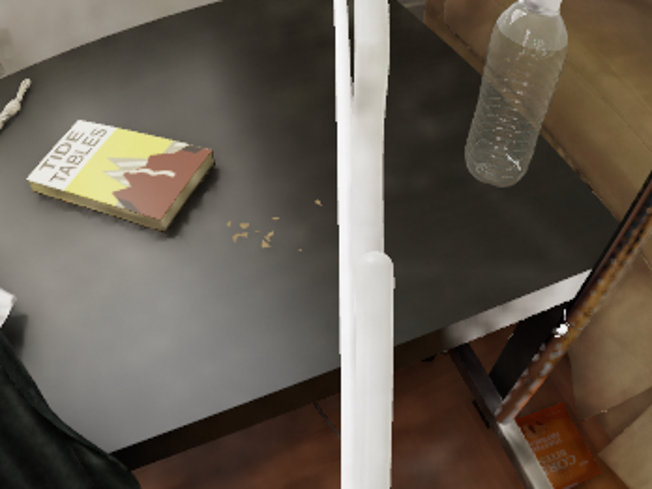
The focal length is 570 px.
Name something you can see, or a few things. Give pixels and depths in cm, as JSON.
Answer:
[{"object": "soft cover book", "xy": [130, 173], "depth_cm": 50.4}, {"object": "white clothes hanger", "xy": [368, 400], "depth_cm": 8.6}, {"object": "clear plastic water bottle", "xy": [497, 137], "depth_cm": 46.6}]

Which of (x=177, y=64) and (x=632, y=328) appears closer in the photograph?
(x=177, y=64)

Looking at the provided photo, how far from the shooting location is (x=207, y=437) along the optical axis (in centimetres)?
40.7

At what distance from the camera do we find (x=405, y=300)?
438 millimetres

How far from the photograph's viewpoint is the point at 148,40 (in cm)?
68.4

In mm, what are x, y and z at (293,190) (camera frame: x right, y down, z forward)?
(-29, -49, 510)

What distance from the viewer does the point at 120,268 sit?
0.460 meters

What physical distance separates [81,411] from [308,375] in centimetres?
17.3

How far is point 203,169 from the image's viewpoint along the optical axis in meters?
0.514

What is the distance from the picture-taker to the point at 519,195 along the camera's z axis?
508 millimetres

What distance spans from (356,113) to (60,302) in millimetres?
414

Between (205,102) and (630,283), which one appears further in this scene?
(630,283)

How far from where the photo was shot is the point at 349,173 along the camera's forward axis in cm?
19.9

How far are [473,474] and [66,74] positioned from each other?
0.799 metres

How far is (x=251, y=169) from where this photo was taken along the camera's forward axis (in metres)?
0.527

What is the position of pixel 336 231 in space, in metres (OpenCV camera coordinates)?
(0.009, -0.011, 0.480)

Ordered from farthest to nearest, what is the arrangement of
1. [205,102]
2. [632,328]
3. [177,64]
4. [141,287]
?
[632,328] > [177,64] > [205,102] > [141,287]

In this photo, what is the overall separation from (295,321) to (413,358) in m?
0.102
